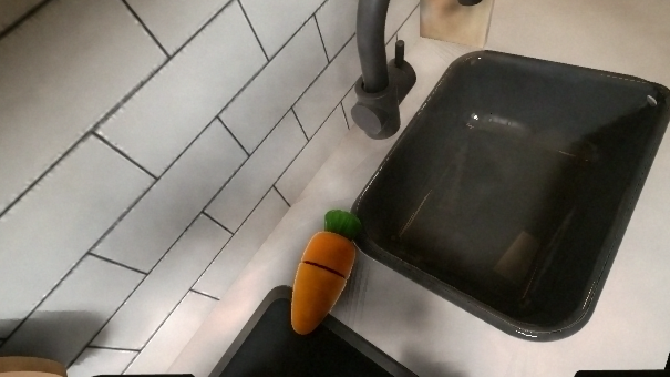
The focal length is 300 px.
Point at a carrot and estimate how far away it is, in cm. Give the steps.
Pixel: (317, 284)
Endpoints: (302, 334), (324, 267)
Size in pixels = √((324 - 302)² + (334 - 267)²) = 71 px
Physical size ≈ 4.8 cm
Depth = focal length × physical size / size in pixels = 300 × 4.8 / 71 = 20.3 cm
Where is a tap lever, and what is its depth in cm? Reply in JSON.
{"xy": [399, 43], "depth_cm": 24.3}
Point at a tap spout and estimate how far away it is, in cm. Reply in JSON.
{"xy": [374, 13], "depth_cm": 19.3}
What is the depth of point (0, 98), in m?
0.10
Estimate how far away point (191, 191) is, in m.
0.18
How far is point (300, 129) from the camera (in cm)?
23.8
